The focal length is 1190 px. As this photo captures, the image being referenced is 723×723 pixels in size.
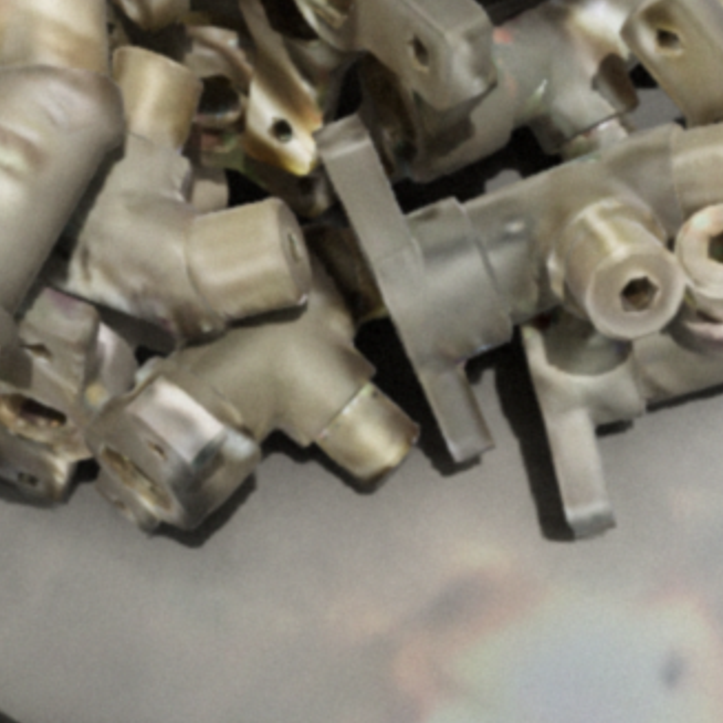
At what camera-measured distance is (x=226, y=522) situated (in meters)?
0.139

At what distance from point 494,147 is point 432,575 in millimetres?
47

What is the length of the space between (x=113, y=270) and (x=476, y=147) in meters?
0.040

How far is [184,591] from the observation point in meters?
0.137

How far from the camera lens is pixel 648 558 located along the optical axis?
0.124 meters

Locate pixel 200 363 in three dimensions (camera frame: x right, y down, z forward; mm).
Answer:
(-16, 1, 123)

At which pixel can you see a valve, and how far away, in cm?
(587,374), 11.9 cm

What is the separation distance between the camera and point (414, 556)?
13.1 centimetres

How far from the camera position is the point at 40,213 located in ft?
0.361

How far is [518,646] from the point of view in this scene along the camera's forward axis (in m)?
0.124

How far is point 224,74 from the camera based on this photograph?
5.28 inches

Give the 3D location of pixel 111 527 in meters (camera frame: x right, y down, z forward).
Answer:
(-0.029, 0.020, 0.143)

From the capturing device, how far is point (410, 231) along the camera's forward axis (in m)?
0.116
